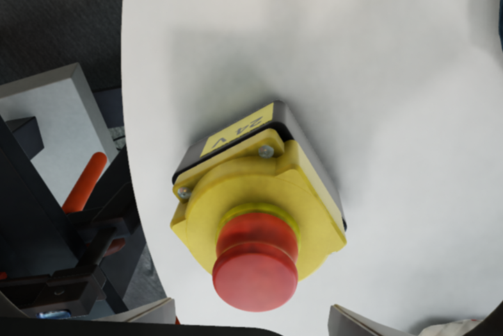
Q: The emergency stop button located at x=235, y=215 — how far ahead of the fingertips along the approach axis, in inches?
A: Looks like 1.5 inches.
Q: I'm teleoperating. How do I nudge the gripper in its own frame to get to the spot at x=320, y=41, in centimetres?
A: Move 3.3 centimetres right, 8.2 centimetres up and 10.2 centimetres forward.
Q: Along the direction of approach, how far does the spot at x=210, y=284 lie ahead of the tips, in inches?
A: It's 4.1 inches.
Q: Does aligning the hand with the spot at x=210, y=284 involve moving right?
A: No.
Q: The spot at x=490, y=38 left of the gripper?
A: No.
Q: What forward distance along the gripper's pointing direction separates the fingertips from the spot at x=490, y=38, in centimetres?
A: Close to 10.0 centimetres.
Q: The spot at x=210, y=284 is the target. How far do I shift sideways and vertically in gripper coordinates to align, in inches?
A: In the gripper's frame, pointing the fingers straight at the spot at x=210, y=284 calls for a shift of 1.5 inches left and 3.9 inches down.
